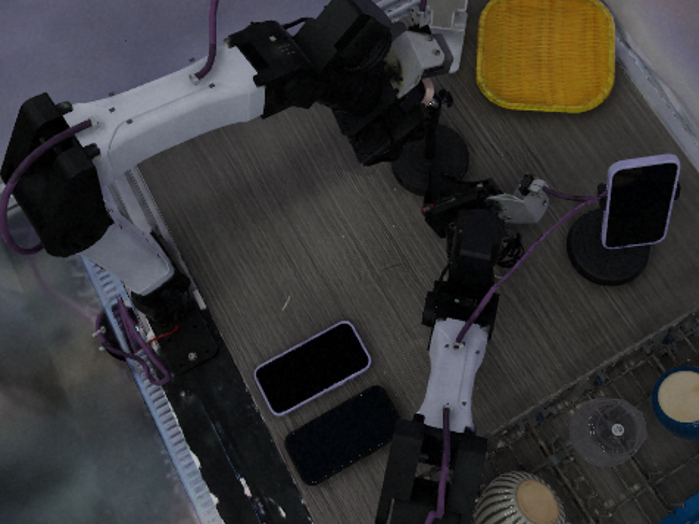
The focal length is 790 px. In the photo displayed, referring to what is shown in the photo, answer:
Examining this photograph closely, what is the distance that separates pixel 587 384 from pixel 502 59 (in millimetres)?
516

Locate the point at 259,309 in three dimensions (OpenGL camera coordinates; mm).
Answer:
(-126, -67, -1105)

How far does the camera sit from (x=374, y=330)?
1.082 m

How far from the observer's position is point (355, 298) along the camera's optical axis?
1.098 meters

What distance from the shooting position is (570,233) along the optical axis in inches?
42.87

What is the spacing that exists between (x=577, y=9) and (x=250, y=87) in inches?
26.24

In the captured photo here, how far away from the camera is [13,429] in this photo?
108.4 cm

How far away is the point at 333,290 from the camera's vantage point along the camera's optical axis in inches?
43.47

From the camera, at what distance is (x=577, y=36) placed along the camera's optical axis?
1.191 metres

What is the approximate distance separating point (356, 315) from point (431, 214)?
7.02 inches

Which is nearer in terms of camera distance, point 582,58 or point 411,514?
point 411,514

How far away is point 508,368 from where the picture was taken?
1.050 m

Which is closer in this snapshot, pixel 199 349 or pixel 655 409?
pixel 655 409

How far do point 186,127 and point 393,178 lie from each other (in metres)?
0.458

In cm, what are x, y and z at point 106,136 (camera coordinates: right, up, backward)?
(-21.2, 11.0, -69.7)

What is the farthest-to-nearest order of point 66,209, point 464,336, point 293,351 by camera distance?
point 293,351 → point 464,336 → point 66,209

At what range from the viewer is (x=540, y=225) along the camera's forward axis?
110.8cm

